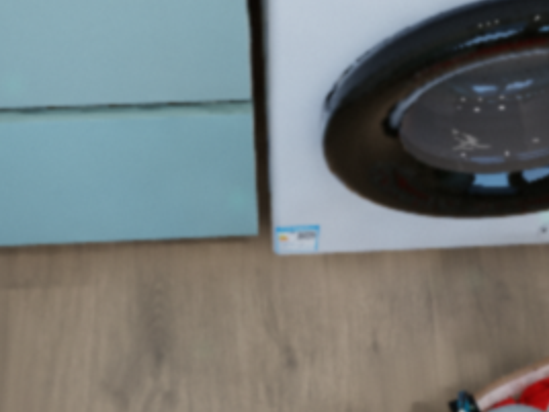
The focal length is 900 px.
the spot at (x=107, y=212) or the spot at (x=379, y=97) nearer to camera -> spot at (x=379, y=97)
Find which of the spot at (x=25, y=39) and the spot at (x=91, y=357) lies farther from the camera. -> spot at (x=91, y=357)
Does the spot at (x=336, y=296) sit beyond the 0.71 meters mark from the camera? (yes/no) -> Yes
